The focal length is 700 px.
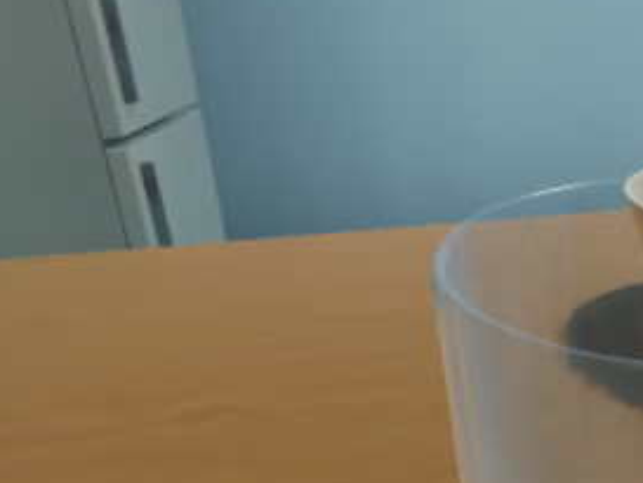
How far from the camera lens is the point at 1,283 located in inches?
18.68

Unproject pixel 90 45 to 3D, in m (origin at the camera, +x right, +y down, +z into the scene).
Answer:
(-0.415, -0.355, 1.452)

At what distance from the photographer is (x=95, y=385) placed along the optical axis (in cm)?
31.9

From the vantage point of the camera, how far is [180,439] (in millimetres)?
265

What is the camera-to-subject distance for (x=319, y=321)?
0.351 meters

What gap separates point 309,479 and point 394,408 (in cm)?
4.8

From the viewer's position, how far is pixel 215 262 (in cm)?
46.3

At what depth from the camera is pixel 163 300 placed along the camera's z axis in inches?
16.10

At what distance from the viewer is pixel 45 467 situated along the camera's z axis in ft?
0.857

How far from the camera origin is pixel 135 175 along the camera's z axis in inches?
60.22

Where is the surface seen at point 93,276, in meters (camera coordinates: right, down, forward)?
(-0.137, 0.025, 0.466)

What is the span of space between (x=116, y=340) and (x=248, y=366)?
8.3 centimetres

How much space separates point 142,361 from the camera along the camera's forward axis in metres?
0.335

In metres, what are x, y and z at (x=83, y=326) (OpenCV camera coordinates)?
(-0.119, 0.046, 0.387)
